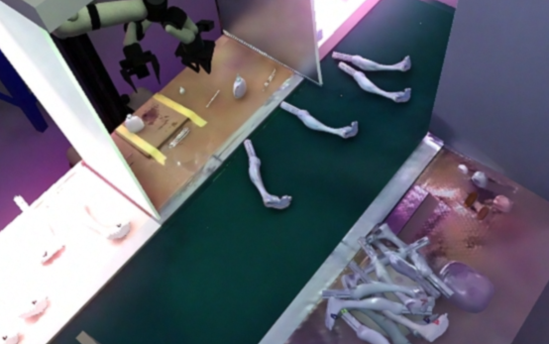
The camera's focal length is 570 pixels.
the white doll leg located at (x=361, y=61) depth estimate:
1.73 m
point (x=440, y=279) camera range:
1.34 m
foreground pick, point (x=253, y=26) vs point (x=60, y=12):
point (x=60, y=12)
camera depth of point (x=48, y=59):
1.06 m
point (x=185, y=112) distance to camera:
1.71 m
point (x=405, y=186) camera distance:
1.51 m
depth of point (x=32, y=284):
1.48 m
distance between point (x=60, y=12) and the white doll leg located at (x=361, y=61):
1.06 m
